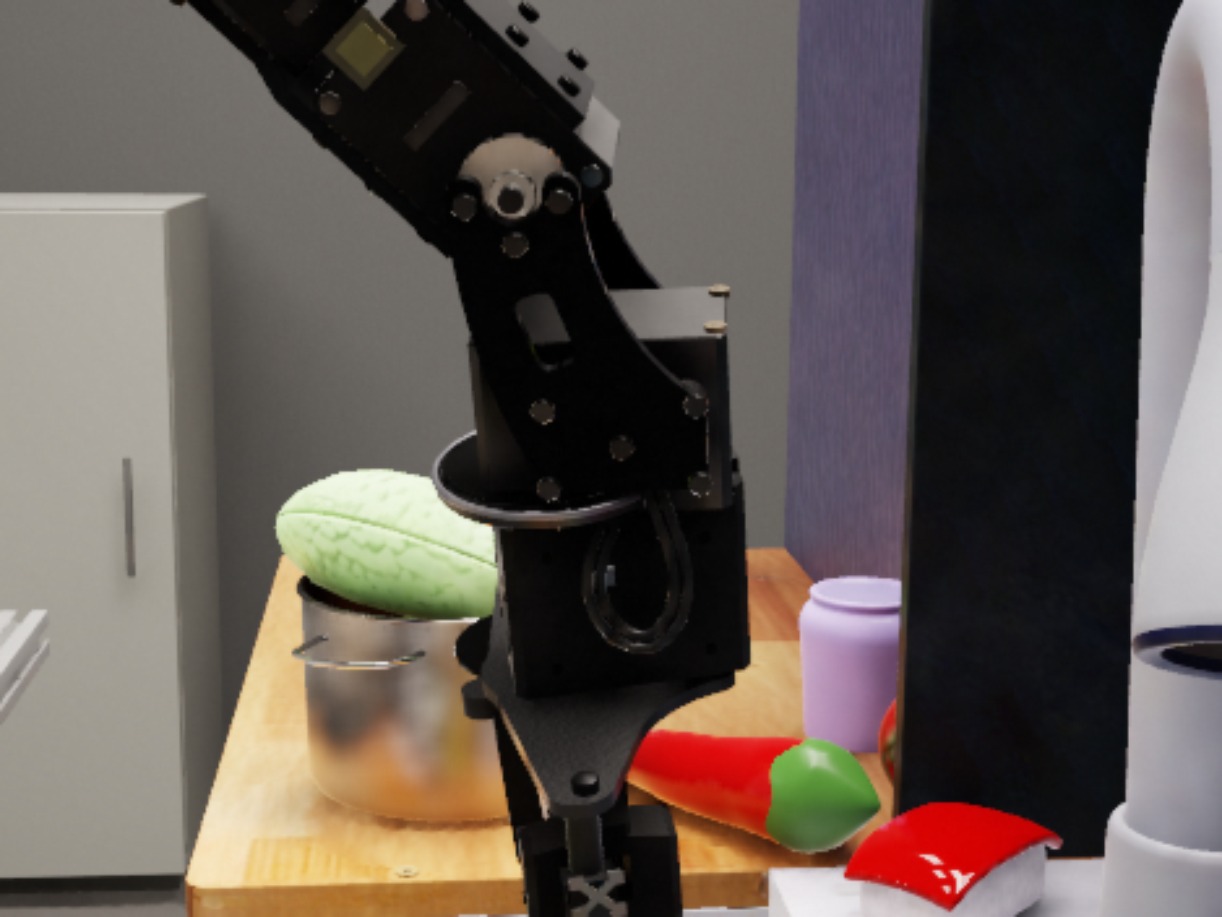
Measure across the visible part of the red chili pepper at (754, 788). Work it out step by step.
Real size ~ 2.9 cm
Endpoints: (740, 828), (774, 737)
Apparent size = sqrt((774 - 740)**2 + (828 - 737)**2) = 97 px
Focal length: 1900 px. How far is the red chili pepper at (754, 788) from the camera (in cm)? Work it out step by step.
Distance = focal length * real size / apparent size = 1900 * 2.9 / 97 = 56.8 cm
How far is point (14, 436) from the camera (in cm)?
219.9
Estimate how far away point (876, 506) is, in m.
0.772
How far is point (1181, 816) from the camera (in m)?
0.371
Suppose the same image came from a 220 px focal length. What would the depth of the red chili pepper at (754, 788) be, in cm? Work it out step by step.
Distance = focal length * real size / apparent size = 220 * 2.9 / 97 = 6.6 cm
